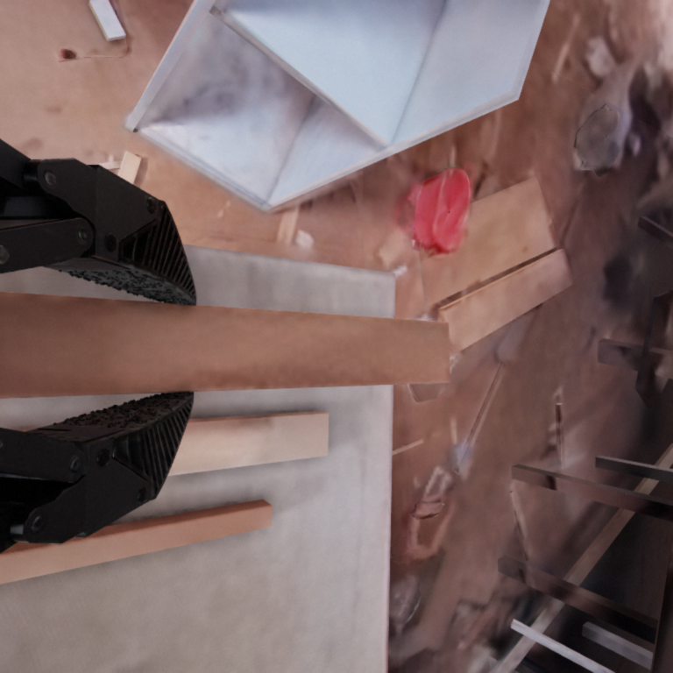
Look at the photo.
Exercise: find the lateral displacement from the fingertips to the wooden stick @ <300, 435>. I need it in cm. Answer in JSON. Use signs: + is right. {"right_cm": 3.3}
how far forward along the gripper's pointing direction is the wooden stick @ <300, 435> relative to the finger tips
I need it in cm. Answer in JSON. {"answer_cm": 8.7}
